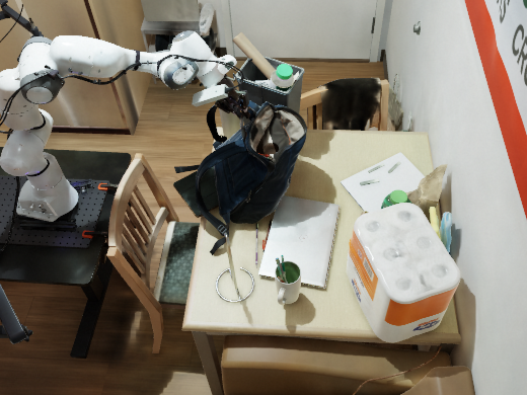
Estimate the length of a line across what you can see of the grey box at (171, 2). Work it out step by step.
Actual size ~ 34.0 cm
Edge pixels: (141, 2), (197, 2)
Size in the image = 197 - 141 = 56 px
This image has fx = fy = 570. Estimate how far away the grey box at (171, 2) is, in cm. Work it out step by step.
Distance from the camera = focal length * actual size / size in the image = 570 * 34.0 / 56 = 346.1 cm
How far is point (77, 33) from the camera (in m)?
2.90
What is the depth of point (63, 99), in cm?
327.4
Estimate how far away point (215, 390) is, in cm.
236.8
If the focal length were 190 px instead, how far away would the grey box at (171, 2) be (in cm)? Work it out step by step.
Distance from the camera = focal length * actual size / size in the image = 190 * 34.0 / 56 = 115.4 cm
